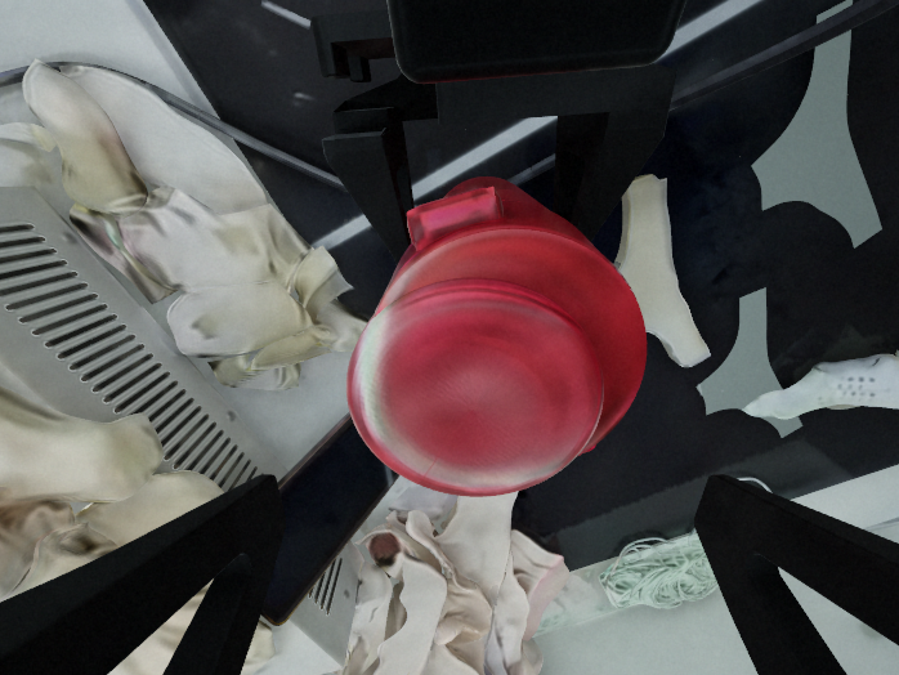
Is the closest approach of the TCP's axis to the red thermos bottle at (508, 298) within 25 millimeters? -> No.
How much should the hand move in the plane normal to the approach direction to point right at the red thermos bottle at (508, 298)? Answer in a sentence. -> To center the red thermos bottle at (508, 298) on the tool axis, the gripper moves 3 millimeters right and 39 millimeters up.
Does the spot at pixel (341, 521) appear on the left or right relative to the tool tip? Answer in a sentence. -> Measured against the claw, the spot at pixel (341, 521) lies left.
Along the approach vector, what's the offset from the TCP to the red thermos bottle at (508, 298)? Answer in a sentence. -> In the pointing direction, the distance still to close between the jaws and the red thermos bottle at (508, 298) is 14 millimeters.
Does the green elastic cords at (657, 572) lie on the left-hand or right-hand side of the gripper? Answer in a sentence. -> Relative to the end effector, the green elastic cords falls on the right.
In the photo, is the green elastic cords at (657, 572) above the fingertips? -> No.
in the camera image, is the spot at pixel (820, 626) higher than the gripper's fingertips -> No.
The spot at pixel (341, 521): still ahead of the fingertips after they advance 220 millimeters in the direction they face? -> No.
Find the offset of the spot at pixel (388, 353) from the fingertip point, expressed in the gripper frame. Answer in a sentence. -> Along the gripper's own axes, the spot at pixel (388, 353) is offset from the fingertips by 22 millimeters left, 27 millimeters up and 15 millimeters forward.
